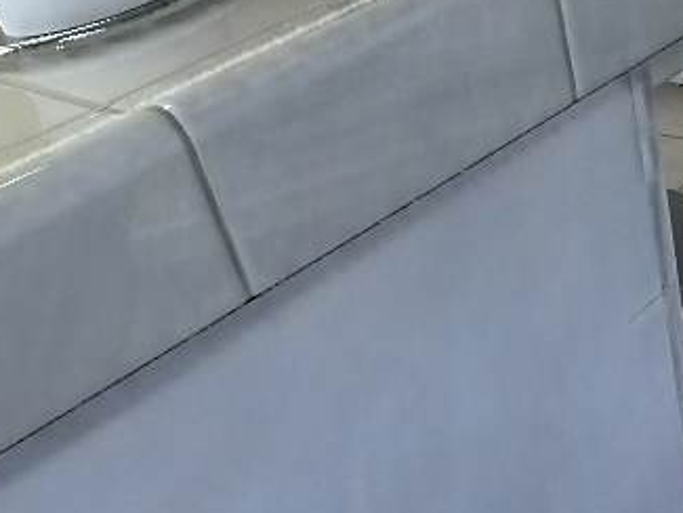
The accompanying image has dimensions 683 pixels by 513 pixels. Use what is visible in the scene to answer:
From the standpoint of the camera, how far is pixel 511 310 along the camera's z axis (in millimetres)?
410

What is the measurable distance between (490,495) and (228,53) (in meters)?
0.211

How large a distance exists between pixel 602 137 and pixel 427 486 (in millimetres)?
161

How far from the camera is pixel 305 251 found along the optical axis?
33.1 centimetres

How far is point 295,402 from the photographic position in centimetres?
35.8

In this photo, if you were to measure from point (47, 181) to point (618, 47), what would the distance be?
0.740 ft

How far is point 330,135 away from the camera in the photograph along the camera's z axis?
1.075ft

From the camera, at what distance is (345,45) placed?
32.7 centimetres

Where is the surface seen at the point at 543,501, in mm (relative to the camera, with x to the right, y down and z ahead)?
(92, 112, 450)

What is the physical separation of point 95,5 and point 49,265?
0.182 meters

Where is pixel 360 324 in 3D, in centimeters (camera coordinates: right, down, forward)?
(0.7, 2.5, 36.7)

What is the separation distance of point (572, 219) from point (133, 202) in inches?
7.76

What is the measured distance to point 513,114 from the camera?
37.1 centimetres

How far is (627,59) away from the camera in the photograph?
15.76 inches

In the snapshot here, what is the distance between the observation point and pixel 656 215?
45.3 centimetres

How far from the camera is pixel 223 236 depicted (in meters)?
0.314

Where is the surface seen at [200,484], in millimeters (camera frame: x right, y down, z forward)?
(-47, 77, 344)
